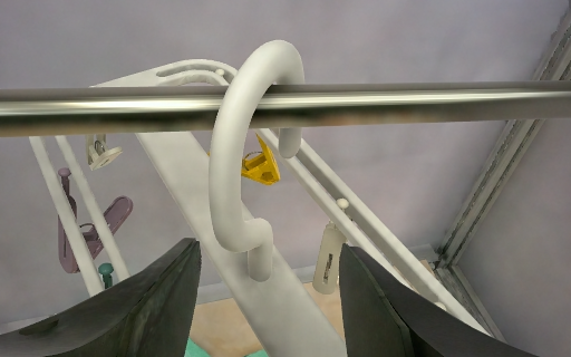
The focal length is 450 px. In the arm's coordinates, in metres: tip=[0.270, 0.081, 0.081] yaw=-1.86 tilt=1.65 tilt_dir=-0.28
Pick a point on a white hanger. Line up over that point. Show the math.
White hanger: at (201, 185)
Where the gripper would land: (261, 314)
Gap right in the image ≈ -0.033 m
Gap up in the image ≈ 0.065 m
Image right, in the arm's axes = (cos(yaw), sin(yaw)) = (cos(-1.86), sin(-1.86)) = (-0.285, -0.958)
Image up, in the arm's axes = (-sin(yaw), cos(yaw)) = (0.958, -0.285)
Move = gap right × image right + gap up × image up = -0.033 × (-0.285, -0.958) + 0.065 × (0.958, -0.285) = (0.072, 0.013) m
Target = tip + move = (0.270, 0.081) + (0.072, 0.013) = (0.342, 0.094) m
Distance to move = √(0.072² + 0.013²) = 0.073 m
Lined up before the move (within 0.02 m)? 0.073 ≥ 0.02, so no
